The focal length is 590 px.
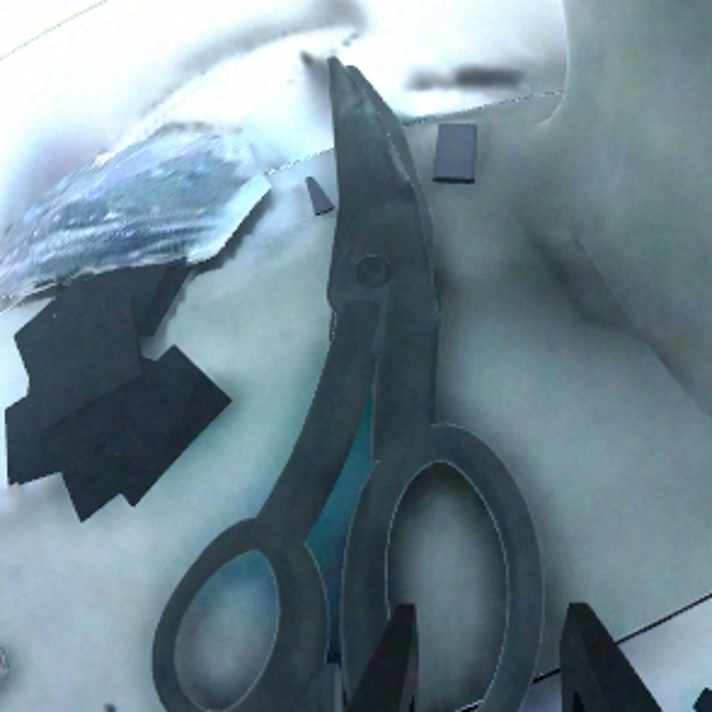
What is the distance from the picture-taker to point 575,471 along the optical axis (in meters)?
0.13

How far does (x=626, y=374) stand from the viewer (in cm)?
14.3

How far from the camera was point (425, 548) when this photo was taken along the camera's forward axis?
0.13 metres

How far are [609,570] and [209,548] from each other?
3.71 inches

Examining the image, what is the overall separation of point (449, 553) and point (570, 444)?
0.04 m

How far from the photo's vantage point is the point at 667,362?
142 millimetres

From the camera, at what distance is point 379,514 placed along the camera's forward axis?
0.12 m

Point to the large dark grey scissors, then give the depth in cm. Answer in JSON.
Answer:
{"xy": [362, 325], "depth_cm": 14.6}

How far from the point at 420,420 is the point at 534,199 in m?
0.09

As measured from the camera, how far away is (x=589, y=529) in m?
0.12

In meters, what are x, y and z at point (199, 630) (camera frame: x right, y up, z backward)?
(-0.041, -0.064, -0.129)

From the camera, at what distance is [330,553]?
5.23 inches

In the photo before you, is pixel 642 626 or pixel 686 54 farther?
pixel 642 626

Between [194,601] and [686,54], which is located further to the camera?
[194,601]

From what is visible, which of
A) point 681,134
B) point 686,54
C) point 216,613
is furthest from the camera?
point 216,613

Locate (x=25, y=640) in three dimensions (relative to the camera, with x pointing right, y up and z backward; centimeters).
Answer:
(-9.8, -7.2, -13.6)

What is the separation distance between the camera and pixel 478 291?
161 millimetres

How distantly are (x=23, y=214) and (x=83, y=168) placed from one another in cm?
3.0
